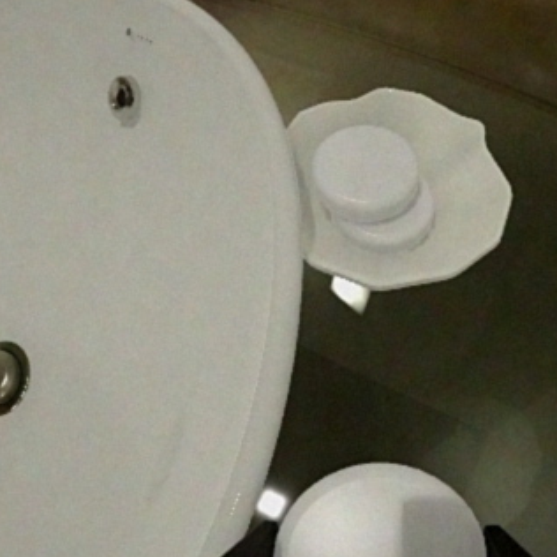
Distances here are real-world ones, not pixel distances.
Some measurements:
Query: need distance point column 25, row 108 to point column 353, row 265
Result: 0.272 metres
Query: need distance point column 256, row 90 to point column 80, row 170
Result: 0.171 metres
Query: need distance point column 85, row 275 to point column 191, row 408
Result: 0.146 metres
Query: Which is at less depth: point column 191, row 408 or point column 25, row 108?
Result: Point column 191, row 408
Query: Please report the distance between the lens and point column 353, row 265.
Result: 0.205 metres
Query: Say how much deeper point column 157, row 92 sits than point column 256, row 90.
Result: 0.070 metres
